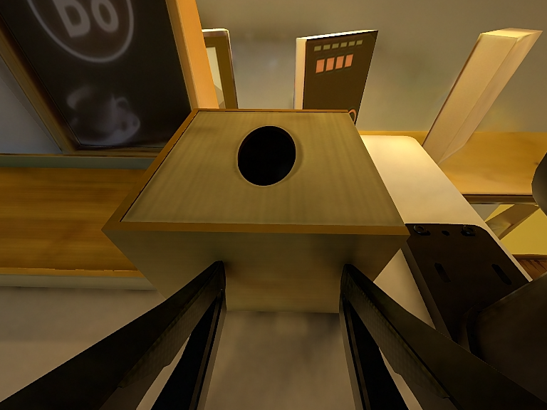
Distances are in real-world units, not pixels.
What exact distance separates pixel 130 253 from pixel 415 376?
10.6 centimetres

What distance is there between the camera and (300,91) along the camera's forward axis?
0.355 m

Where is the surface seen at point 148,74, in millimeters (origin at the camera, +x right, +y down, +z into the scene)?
(-115, -121, 210)

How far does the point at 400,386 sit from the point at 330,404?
0.127ft

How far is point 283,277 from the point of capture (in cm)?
10.8

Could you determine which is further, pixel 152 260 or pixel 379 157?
pixel 379 157

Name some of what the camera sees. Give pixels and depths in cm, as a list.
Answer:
- cream book [468, 102]: 36.4 cm
- dark brown book [331, 75]: 35.9 cm
- light wooden tissue box [320, 181]: 10.5 cm

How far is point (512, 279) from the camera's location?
0.470 feet

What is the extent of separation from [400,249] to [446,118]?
1.212 ft

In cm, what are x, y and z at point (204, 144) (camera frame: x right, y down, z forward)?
(-4.0, -3.5, 13.2)

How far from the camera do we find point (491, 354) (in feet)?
0.330

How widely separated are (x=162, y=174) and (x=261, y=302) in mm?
91

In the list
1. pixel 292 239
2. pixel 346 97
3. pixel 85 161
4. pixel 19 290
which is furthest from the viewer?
pixel 346 97

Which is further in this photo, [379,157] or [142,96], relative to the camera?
[379,157]

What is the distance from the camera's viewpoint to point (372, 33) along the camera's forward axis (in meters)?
0.354

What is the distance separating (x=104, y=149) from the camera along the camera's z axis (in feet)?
0.855

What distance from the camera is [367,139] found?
30.2 centimetres

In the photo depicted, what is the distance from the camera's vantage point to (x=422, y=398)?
0.145ft
